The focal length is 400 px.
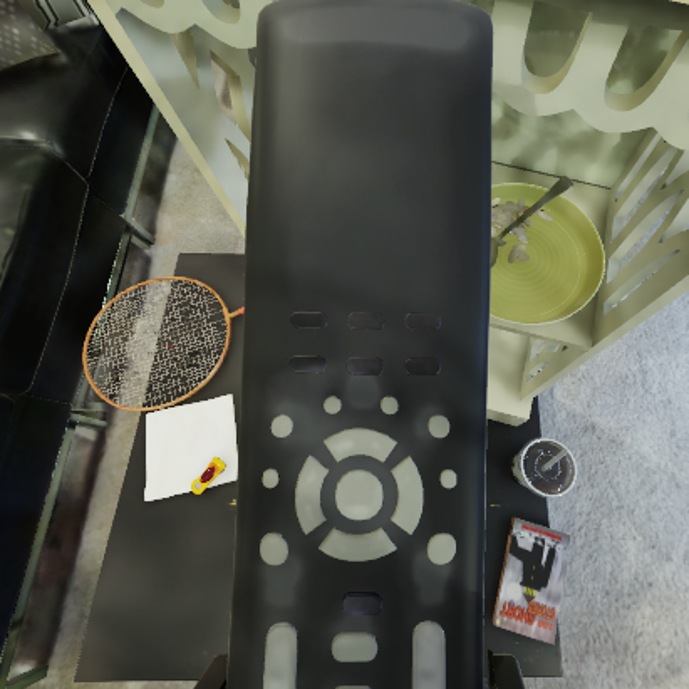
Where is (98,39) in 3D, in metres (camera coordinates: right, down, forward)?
(-0.634, -0.868, 1.319)

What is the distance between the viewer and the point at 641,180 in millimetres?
352

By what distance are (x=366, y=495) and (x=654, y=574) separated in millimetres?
1317

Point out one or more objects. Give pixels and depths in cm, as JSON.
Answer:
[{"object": "white napkin", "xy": [202, 429], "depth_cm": 86.1}, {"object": "paperback book", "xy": [520, 594], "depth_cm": 63.1}, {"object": "yellow-green plate", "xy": [557, 265], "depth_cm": 41.8}, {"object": "black remote", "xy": [334, 507], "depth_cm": 8.7}]

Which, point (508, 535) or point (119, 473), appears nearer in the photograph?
point (508, 535)

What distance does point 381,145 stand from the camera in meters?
0.094

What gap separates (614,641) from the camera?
0.883 m

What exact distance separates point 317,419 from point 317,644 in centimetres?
4.5

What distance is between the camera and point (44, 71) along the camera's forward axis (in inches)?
49.52

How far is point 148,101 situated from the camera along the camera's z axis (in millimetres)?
1535

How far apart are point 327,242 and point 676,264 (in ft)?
1.006

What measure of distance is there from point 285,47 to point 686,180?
33.8 centimetres

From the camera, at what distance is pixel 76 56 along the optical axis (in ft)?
4.177

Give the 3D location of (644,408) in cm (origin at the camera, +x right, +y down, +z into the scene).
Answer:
(94.6, 19.6, 103.2)

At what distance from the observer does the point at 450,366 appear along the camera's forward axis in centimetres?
8.5

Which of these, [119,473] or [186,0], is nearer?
[186,0]

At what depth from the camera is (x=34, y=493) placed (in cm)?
111.6
